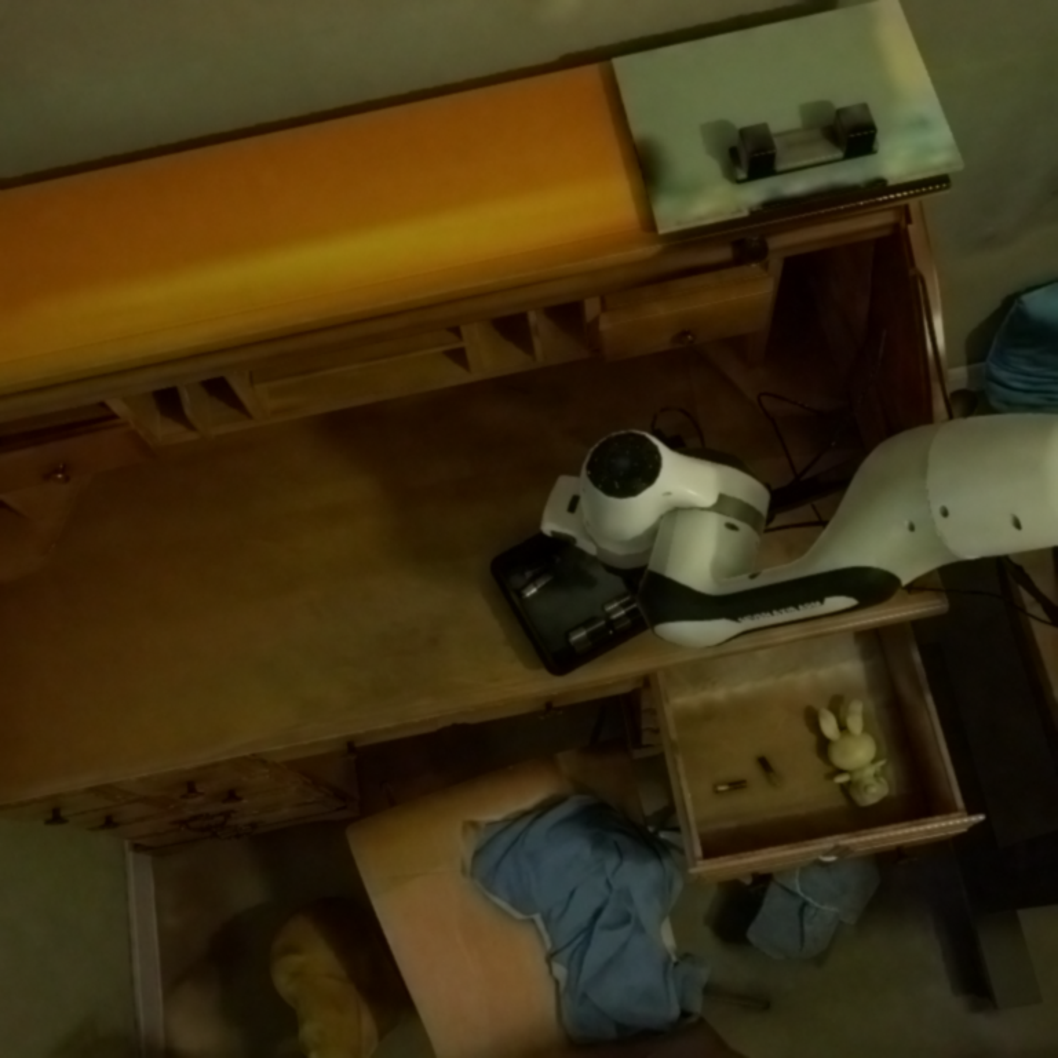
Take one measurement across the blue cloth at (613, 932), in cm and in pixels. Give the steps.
Physical size ≈ 34.4 cm
Endpoints: (537, 811), (672, 1026)
Size in pixels = √((672 - 537)² + (1026 - 811)²) = 254 px
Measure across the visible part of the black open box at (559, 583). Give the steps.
Physical size ≈ 17.5 cm
Endpoints: (532, 536), (601, 655)
Size in pixels = √((601 - 532)² + (655 - 536)²) = 138 px
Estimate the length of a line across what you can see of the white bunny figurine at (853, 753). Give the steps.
Physical size ≈ 6.0 cm
Endpoints: (830, 760), (875, 747)
Size in pixels = √((875 - 830)² + (760 - 747)²) = 47 px
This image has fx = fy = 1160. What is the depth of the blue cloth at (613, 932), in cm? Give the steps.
Distance = focal length × physical size / size in pixels = 1160 × 34.4 / 254 = 157.1 cm
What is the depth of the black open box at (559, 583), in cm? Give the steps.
Distance = focal length × physical size / size in pixels = 1160 × 17.5 / 138 = 147.1 cm
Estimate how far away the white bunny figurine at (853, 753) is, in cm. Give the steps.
Distance = focal length × physical size / size in pixels = 1160 × 6.0 / 47 = 148.1 cm
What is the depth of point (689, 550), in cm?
105.3
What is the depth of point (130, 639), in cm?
151.0
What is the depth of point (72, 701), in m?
1.487
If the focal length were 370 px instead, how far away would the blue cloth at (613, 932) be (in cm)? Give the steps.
Distance = focal length × physical size / size in pixels = 370 × 34.4 / 254 = 50.1 cm
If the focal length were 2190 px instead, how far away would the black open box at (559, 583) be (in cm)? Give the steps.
Distance = focal length × physical size / size in pixels = 2190 × 17.5 / 138 = 277.7 cm
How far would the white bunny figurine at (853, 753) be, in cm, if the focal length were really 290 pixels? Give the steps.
Distance = focal length × physical size / size in pixels = 290 × 6.0 / 47 = 37.0 cm
